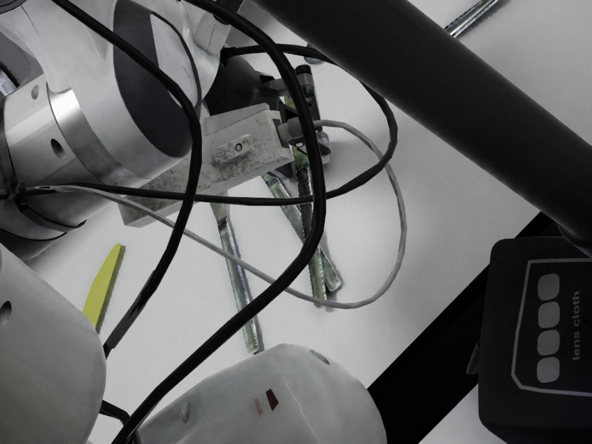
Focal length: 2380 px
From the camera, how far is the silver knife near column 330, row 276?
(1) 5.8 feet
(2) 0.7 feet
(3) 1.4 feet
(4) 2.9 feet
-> 1
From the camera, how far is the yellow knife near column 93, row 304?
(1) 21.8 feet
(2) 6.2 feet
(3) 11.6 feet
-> 2
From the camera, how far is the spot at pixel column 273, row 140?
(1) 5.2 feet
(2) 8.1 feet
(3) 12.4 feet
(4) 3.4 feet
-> 1
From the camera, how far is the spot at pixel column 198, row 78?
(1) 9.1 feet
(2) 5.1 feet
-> 2
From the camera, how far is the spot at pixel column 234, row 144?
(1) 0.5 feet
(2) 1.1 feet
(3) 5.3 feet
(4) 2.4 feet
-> 3
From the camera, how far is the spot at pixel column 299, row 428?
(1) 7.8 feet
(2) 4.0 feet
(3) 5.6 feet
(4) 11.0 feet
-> 2
